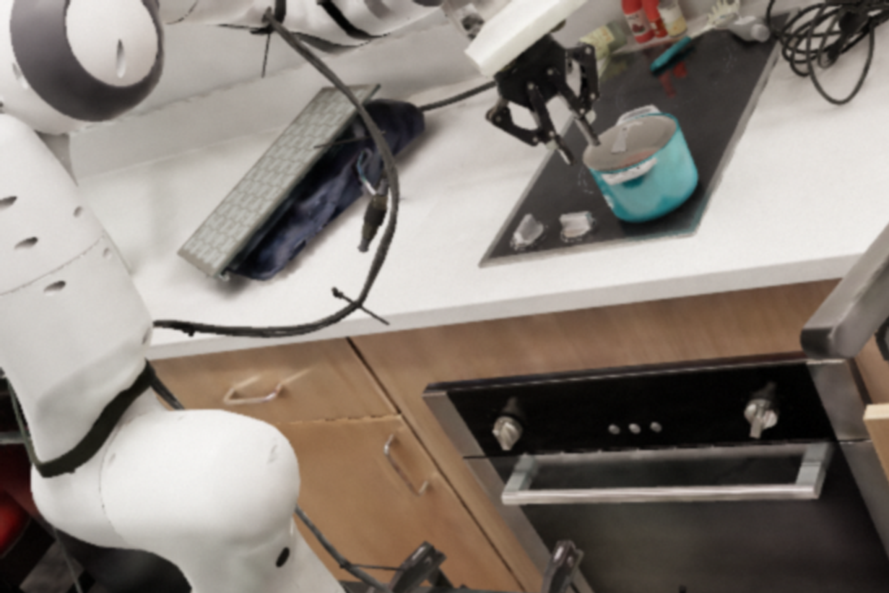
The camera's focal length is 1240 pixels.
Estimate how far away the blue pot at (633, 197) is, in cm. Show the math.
True size: about 11.1 cm
Opposite edges: (599, 189), (685, 141)
Apparent size = sqrt((685 - 599)^2 + (189 - 141)^2) = 98 px
Distance = focal length * true size / apparent size = 1240 * 11.1 / 98 = 140.4 cm
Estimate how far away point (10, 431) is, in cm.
220.7
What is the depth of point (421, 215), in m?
1.737
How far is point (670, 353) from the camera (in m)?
1.450
